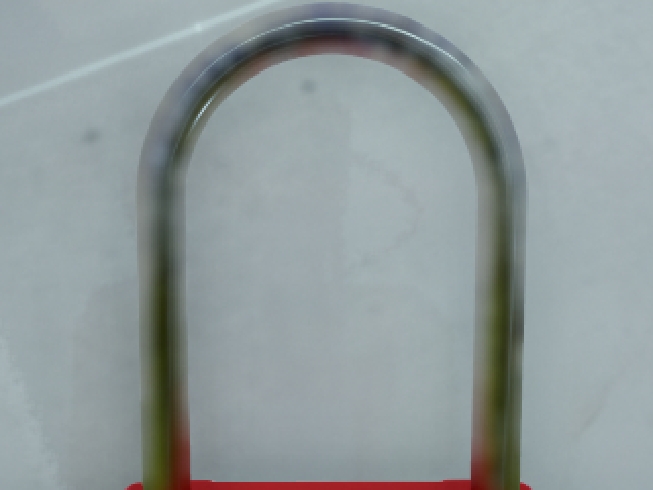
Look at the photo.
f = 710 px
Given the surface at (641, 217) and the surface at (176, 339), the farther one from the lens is the surface at (641, 217).
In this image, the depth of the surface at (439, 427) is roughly 4.4 inches.
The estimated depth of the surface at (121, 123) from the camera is 4.2 inches.
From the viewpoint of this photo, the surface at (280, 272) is 4.3 inches away.
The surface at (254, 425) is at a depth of 4.3 inches.
